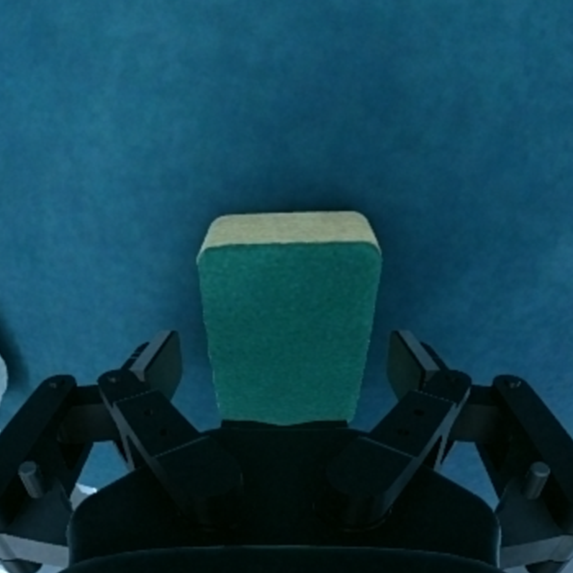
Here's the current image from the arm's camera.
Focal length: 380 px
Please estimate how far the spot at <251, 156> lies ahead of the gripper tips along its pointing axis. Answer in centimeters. 0.6 cm.
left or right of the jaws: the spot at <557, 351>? Right.
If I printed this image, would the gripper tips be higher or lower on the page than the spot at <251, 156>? Lower.
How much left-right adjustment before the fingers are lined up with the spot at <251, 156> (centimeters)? 1.3 cm left.
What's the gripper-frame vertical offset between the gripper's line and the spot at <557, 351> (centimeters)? 2.9 cm down.
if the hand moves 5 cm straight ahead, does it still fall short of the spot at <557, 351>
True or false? False.
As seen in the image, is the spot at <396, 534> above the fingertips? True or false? False.
